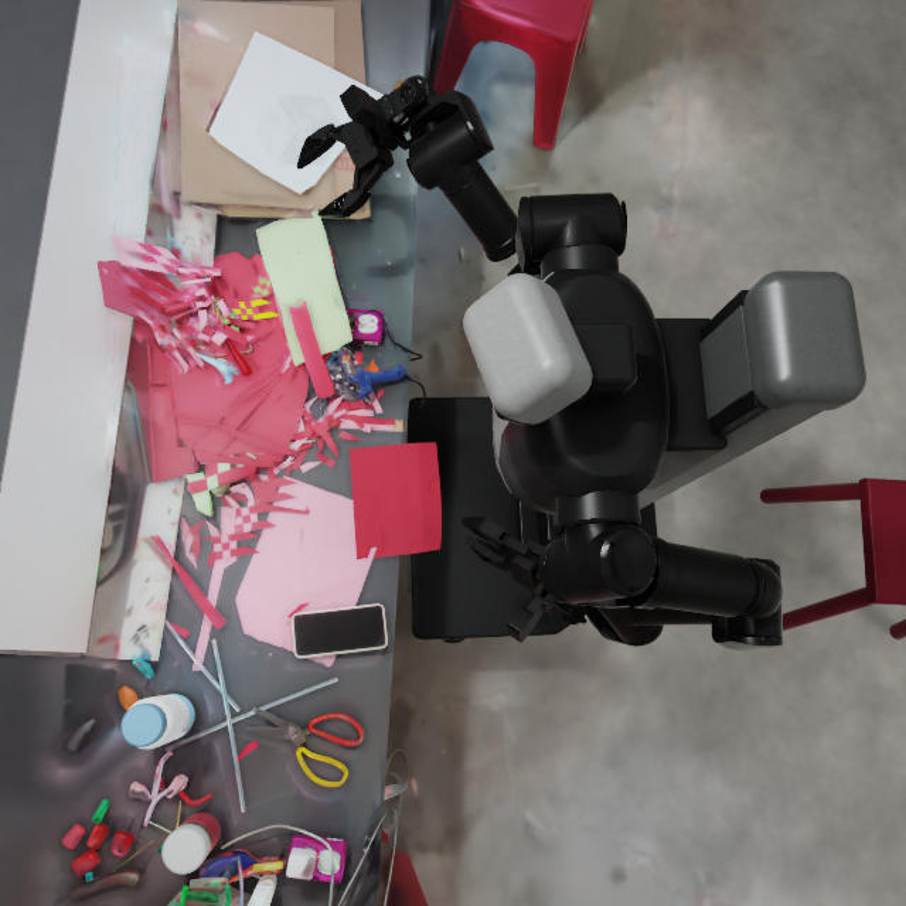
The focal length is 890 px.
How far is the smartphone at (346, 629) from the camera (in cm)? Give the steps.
True size ≈ 16.7 cm
Endpoints: (293, 636), (386, 625)
Size in pixels = √((386 − 293)² + (636 − 625)²) = 94 px
Distance = focal length × true size ÷ size in pixels = 890 × 16.7 ÷ 94 = 158.1 cm
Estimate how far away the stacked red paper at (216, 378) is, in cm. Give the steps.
True size ≈ 22.6 cm
Endpoints: (169, 391), (287, 360)
Size in pixels = √((287 − 169)² + (391 − 360)²) = 122 px
Distance = focal length × true size ÷ size in pixels = 890 × 22.6 ÷ 122 = 164.9 cm
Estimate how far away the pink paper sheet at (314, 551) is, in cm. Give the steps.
True size ≈ 29.7 cm
Endpoints: (277, 646), (338, 494)
Size in pixels = √((338 − 277)² + (646 − 494)²) = 164 px
Distance = focal length × true size ÷ size in pixels = 890 × 29.7 ÷ 164 = 161.2 cm
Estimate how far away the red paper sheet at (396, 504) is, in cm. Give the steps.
True size ≈ 21.1 cm
Endpoints: (393, 444), (400, 554)
Size in pixels = √((400 − 393)² + (554 − 444)²) = 110 px
Distance = focal length × true size ÷ size in pixels = 890 × 21.1 ÷ 110 = 170.7 cm
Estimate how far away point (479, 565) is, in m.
2.102
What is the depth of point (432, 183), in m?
1.413
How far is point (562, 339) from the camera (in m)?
0.970
